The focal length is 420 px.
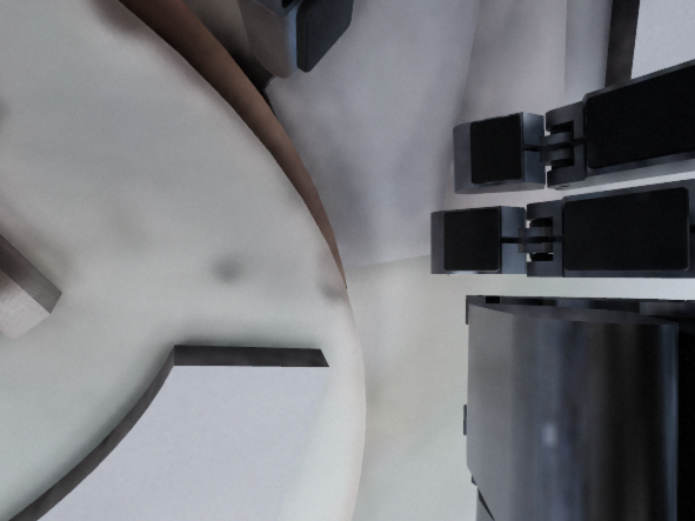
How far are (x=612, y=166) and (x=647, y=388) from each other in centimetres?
10.9

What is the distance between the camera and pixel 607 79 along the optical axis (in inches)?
7.45

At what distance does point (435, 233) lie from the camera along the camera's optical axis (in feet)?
0.511

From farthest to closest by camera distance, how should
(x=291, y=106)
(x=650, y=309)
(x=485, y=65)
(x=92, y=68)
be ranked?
(x=485, y=65) > (x=291, y=106) > (x=92, y=68) > (x=650, y=309)

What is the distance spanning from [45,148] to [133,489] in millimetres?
98

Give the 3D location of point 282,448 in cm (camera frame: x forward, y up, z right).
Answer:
(13.4, -6.1, -2.1)

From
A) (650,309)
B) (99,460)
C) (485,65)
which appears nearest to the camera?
(650,309)

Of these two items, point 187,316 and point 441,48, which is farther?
point 441,48

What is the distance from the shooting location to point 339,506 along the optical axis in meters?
0.171

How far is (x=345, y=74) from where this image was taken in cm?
14.2

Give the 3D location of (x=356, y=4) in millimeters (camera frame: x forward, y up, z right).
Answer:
(135, 81, 3)

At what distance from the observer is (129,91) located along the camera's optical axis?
92mm

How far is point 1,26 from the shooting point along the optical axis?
8.0cm

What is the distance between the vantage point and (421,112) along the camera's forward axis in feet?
0.515

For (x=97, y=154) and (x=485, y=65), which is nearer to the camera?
(x=97, y=154)

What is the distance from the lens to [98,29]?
0.086m

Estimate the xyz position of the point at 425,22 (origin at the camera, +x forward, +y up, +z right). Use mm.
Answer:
(145, 79, 26)

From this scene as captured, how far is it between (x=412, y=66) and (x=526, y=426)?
0.449ft

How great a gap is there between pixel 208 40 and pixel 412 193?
0.299ft

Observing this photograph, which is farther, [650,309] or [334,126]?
[334,126]

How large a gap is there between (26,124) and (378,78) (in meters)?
0.104

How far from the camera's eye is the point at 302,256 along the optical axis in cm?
12.2

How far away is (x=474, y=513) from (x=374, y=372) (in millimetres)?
161
